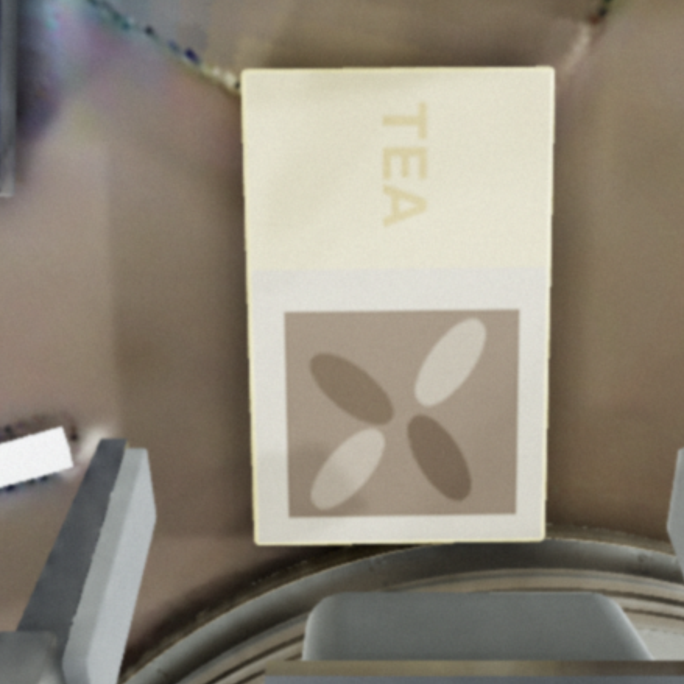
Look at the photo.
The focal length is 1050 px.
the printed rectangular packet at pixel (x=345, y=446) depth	20.2 centimeters.
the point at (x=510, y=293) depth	19.9 centimeters.
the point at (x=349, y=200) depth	19.6 centimeters.
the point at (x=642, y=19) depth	21.4 centimeters.
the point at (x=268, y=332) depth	19.9 centimeters.
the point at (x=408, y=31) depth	21.4 centimeters.
